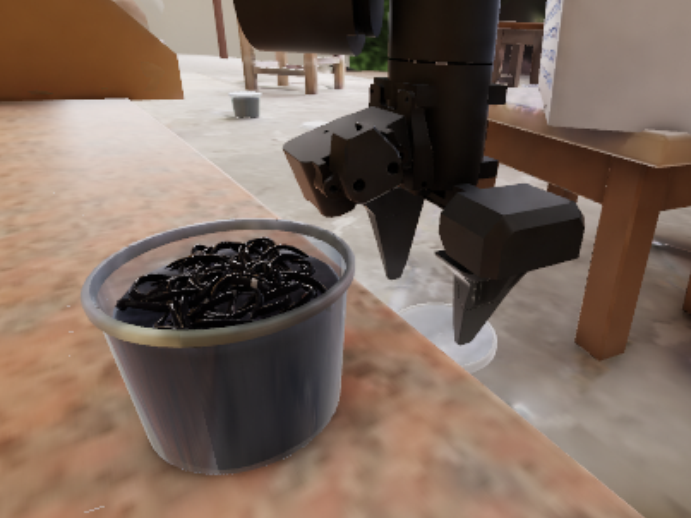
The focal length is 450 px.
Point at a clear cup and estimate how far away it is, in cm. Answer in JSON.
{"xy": [246, 419], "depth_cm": 12.7}
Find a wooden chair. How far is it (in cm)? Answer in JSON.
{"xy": [338, 72], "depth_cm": 190.9}
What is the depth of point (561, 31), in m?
0.233
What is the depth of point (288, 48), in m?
0.243
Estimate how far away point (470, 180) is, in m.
0.251
